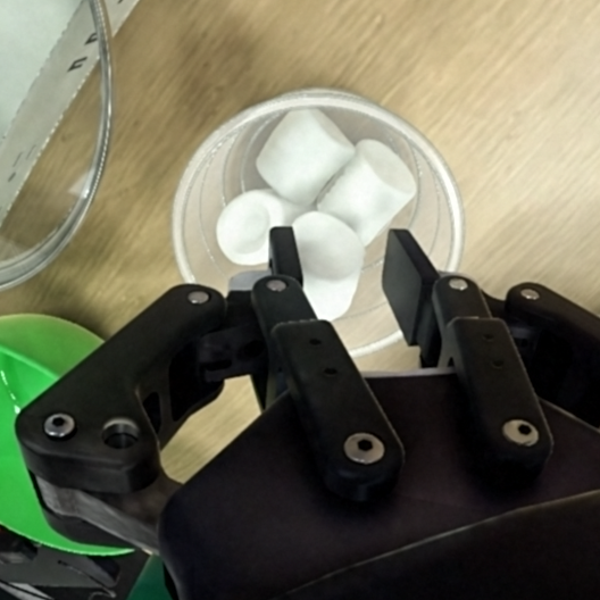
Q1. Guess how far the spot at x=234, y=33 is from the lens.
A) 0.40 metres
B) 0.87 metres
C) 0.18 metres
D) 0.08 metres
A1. C) 0.18 metres

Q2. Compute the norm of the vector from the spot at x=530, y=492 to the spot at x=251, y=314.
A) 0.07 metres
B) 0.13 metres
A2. A) 0.07 metres

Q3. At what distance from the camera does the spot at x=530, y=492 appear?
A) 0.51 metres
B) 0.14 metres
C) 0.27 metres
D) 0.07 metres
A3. D) 0.07 metres

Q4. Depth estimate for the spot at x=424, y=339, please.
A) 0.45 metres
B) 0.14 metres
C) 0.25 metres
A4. B) 0.14 metres

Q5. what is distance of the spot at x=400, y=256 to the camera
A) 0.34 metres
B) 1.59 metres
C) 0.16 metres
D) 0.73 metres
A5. C) 0.16 metres

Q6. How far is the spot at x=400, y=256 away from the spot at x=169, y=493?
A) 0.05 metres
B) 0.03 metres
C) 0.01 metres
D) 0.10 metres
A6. D) 0.10 metres

